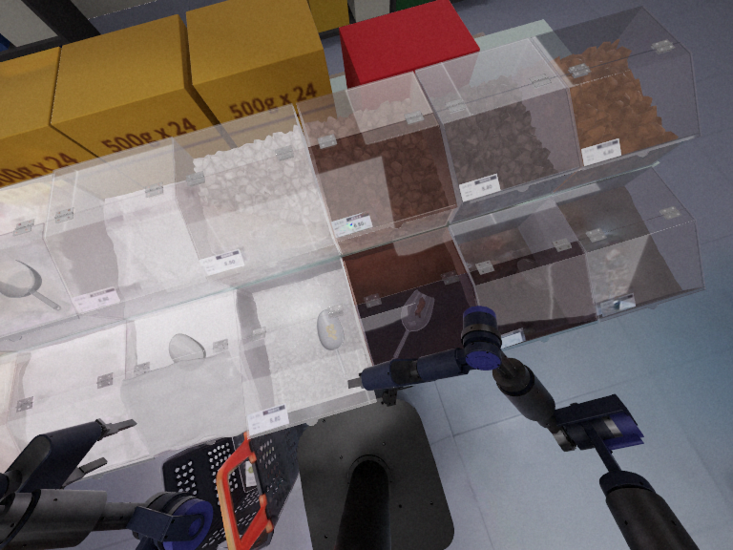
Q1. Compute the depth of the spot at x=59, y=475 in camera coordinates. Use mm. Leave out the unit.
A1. 468

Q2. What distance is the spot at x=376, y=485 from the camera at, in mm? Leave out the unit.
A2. 858

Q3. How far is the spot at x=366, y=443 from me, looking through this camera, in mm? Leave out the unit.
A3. 1062

